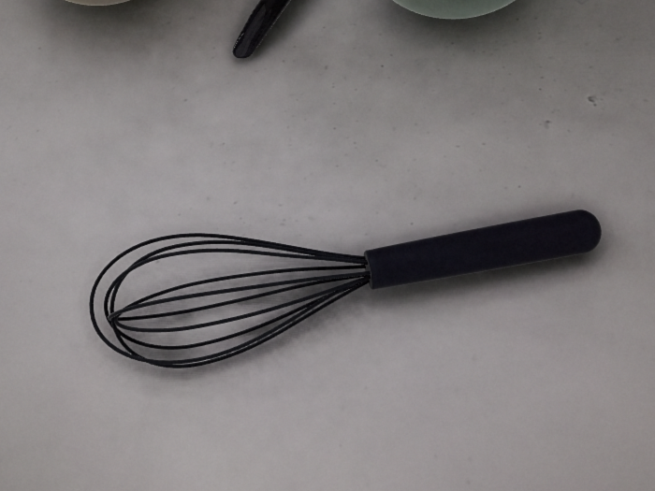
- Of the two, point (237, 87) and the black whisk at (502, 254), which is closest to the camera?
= black whisk at (502, 254)
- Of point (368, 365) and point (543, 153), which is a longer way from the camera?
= point (543, 153)
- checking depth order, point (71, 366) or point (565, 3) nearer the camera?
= point (71, 366)
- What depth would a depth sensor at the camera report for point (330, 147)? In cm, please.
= 44.3
